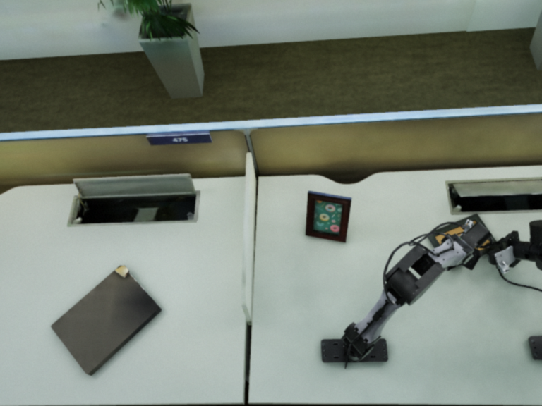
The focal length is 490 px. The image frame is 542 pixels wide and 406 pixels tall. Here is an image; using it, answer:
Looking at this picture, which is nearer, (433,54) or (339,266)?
(339,266)

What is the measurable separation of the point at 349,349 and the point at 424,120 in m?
0.769

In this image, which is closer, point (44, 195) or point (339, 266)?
point (339, 266)

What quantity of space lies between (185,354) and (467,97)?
2235mm

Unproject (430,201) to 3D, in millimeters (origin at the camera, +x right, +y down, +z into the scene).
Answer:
(569, -4, 1738)

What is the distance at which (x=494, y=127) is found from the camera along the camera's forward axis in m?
1.628

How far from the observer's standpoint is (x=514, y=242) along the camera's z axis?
1526 millimetres

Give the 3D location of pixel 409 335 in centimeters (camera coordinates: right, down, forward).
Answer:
(43.3, 41.3, 152.4)

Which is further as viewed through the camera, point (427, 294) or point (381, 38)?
point (381, 38)

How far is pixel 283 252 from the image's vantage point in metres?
1.699

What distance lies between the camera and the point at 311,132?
5.443 ft

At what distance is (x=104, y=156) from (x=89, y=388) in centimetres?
80.1

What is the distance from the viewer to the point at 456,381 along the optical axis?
1.446 meters

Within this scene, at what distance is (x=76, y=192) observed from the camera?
6.257ft

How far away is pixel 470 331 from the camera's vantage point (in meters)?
1.512

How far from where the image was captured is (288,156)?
1781 millimetres

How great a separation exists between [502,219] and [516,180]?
0.174 metres
